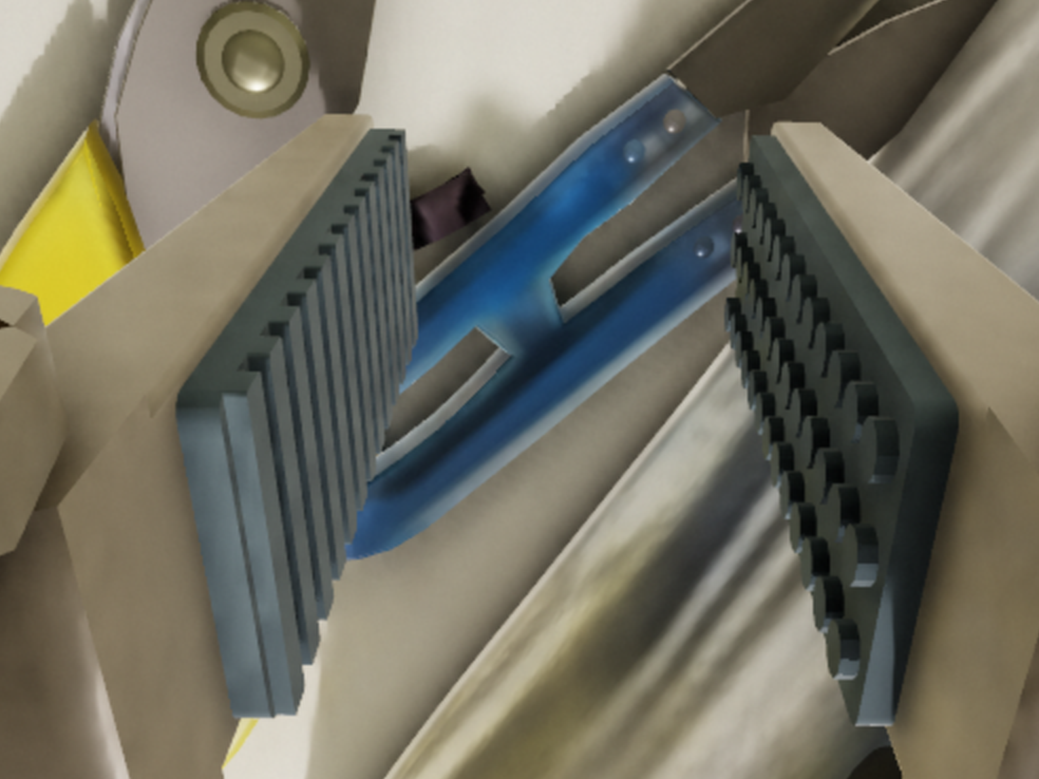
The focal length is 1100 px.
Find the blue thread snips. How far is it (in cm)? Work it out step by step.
Position in the image: (594, 328)
Edges: (591, 128), (724, 289)
Apparent size = sqrt((724 - 591)^2 + (289 - 128)^2) = 209 px
Actual size: about 2.4 cm
Depth = focal length * actual size / apparent size = 1100 * 2.4 / 209 = 12.6 cm
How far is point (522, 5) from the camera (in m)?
0.12
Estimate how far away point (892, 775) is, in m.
0.09
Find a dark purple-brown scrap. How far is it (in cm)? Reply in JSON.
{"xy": [459, 203], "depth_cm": 12.0}
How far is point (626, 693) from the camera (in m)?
0.12
